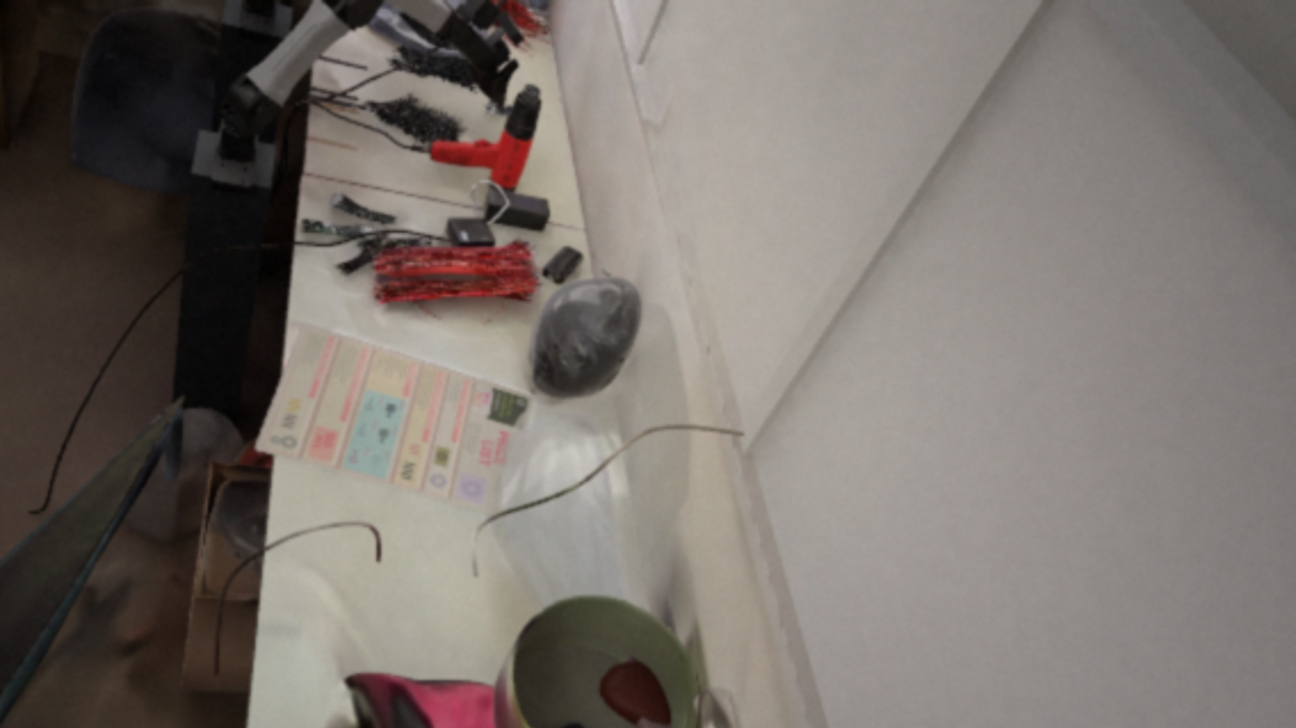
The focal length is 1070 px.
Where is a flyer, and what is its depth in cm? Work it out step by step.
Position in the image: (434, 427)
Opposite edges: (278, 385), (499, 455)
Size in the image = sqrt((499 - 278)**2 + (455 - 385)**2) = 232 px
Actual size ~ 37.2 cm
Distance = focal length * actual size / size in the image = 1070 * 37.2 / 232 = 171.6 cm
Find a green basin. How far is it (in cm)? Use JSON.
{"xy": [562, 662], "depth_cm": 157.9}
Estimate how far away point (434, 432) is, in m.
1.784
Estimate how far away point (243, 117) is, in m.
1.962
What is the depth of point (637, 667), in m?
1.596
